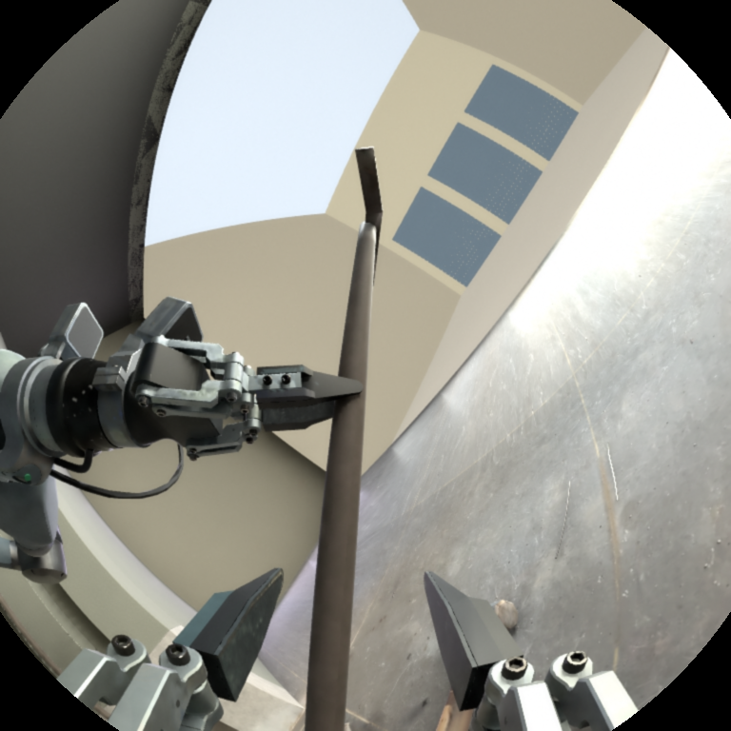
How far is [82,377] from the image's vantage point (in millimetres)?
125

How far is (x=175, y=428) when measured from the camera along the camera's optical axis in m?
0.16

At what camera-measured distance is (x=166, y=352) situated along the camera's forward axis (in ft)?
0.43

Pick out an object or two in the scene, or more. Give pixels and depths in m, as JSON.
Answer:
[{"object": "long thin dark rod", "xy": [333, 671], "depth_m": 0.084}]

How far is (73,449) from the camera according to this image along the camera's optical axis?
0.12m

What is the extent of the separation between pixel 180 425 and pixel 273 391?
6.7 centimetres

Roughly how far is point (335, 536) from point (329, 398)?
0.242 feet

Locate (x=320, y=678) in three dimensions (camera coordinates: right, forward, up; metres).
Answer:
(-0.020, 0.081, -0.137)

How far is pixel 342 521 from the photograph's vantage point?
130 mm

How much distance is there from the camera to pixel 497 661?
0.04 m

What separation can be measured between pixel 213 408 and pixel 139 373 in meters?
0.04

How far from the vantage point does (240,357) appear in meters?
0.15

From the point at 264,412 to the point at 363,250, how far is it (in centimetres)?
17.3

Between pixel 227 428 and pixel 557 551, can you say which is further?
pixel 557 551

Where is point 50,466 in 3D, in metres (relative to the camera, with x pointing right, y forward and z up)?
(-0.223, 0.123, -0.072)

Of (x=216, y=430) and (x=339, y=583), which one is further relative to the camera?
(x=216, y=430)

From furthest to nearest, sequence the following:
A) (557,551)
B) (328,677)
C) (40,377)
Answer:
(557,551)
(40,377)
(328,677)

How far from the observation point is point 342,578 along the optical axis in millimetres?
113
